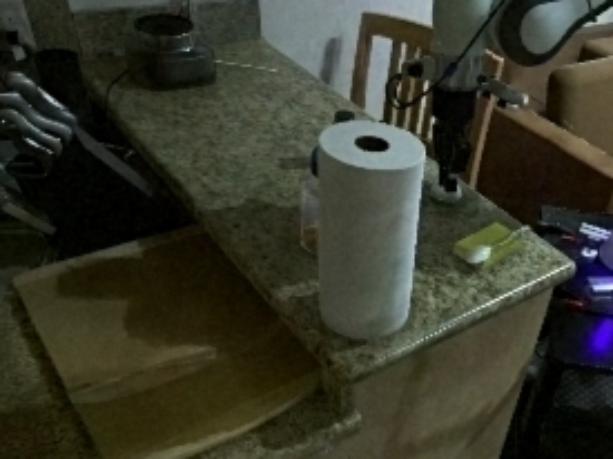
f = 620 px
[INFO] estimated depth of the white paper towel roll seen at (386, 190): 0.756 meters
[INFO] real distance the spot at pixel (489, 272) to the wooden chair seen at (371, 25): 1.121 meters
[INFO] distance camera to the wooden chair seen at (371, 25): 1.924 meters
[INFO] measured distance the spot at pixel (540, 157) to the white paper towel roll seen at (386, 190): 1.540 meters
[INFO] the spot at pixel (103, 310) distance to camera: 1.107 meters
